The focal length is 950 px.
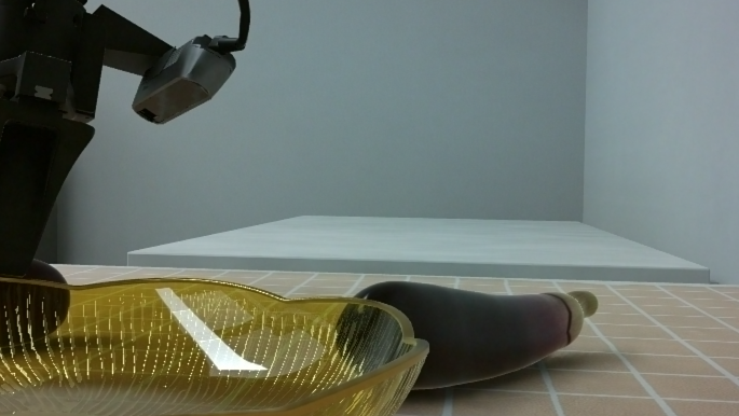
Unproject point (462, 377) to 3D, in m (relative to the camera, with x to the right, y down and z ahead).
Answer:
(0.036, 0.066, 0.370)

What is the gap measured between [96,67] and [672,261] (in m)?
0.993

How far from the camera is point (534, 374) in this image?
0.410m

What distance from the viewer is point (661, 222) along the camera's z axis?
160.7cm

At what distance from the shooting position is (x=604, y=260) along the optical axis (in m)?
1.289

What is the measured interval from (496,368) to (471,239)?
1.305 m

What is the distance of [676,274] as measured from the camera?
1199 millimetres

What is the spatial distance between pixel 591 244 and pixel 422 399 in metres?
1.319

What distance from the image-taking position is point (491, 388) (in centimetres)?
38.0

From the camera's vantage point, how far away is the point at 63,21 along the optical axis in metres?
0.456

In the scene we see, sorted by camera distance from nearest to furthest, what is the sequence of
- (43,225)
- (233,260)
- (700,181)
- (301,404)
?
(301,404), (43,225), (233,260), (700,181)

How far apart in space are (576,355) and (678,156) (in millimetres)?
1111

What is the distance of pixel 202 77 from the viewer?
0.441m

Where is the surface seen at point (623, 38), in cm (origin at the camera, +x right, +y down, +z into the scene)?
(53.9, -36.2, 205.3)

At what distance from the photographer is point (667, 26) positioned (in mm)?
1594

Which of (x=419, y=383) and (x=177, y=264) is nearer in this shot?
(x=419, y=383)

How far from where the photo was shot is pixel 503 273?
1220 millimetres

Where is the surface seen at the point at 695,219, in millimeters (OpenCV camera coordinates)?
(461, 16, 1373)

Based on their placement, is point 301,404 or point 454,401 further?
point 454,401

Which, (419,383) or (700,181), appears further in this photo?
(700,181)

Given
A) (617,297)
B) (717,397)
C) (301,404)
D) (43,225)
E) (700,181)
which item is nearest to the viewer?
(301,404)

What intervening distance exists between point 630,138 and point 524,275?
2.680 feet

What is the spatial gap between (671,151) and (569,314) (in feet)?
3.864
